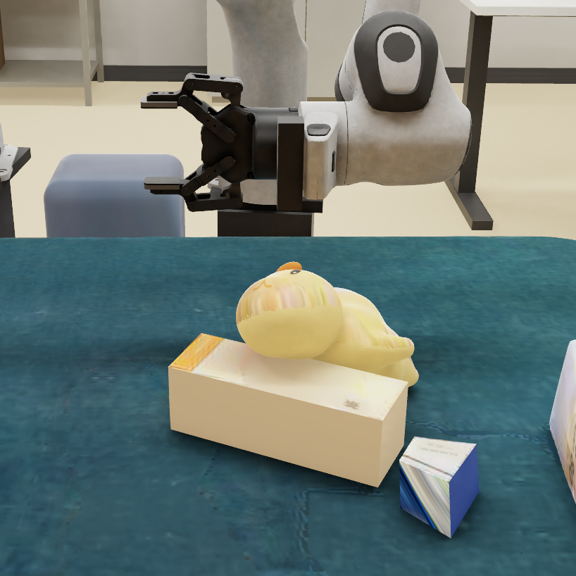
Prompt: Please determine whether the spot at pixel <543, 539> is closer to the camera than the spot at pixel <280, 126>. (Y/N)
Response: Y.

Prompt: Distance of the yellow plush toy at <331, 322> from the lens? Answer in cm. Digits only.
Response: 92.4

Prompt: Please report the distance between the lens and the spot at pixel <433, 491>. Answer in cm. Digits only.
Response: 82.4

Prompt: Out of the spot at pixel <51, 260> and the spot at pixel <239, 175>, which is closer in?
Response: spot at pixel <239, 175>

